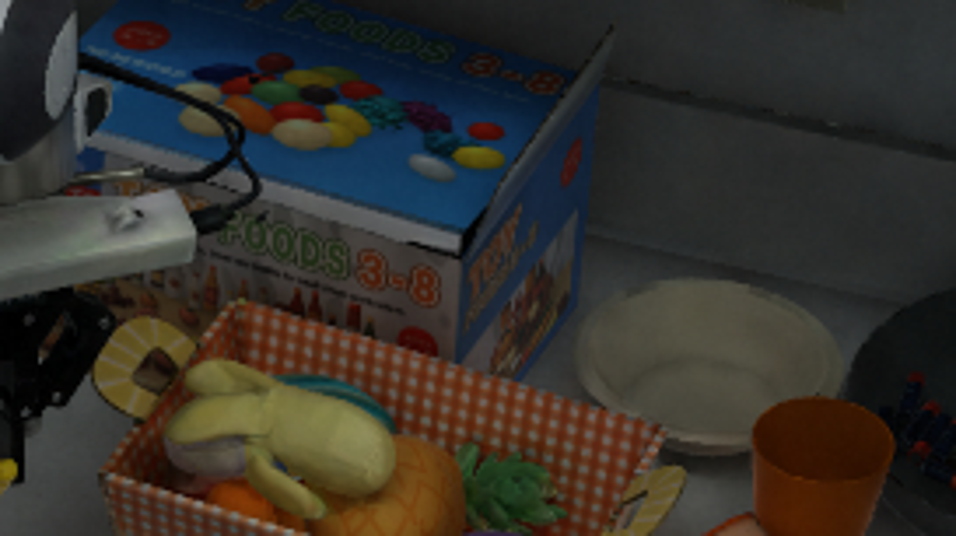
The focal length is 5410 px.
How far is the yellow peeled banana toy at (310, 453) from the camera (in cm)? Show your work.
Real size ≈ 11.6 cm
Edge pixels: (186, 406), (386, 483)
Apparent size = √((386 - 186)² + (483 - 406)²) = 214 px
Depth = focal length × real size / apparent size = 5410 × 11.6 / 214 = 293.3 cm
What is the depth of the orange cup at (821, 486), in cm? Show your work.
Real size ≈ 7.2 cm
Edge pixels: (753, 463), (875, 504)
Apparent size = √((875 - 753)² + (504 - 463)²) = 129 px
Depth = focal length × real size / apparent size = 5410 × 7.2 / 129 = 302.0 cm
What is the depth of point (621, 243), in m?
3.28
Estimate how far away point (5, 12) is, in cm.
264.2
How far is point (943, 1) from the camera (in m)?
3.14
